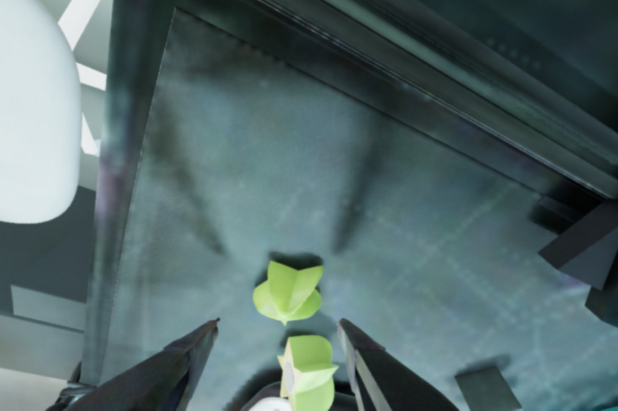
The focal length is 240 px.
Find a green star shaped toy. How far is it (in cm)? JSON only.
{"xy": [300, 298], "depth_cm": 13.7}
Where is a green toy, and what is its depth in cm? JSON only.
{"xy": [302, 352], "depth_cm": 17.4}
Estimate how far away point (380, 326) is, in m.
0.183
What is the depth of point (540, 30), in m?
0.094
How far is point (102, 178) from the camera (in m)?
0.124
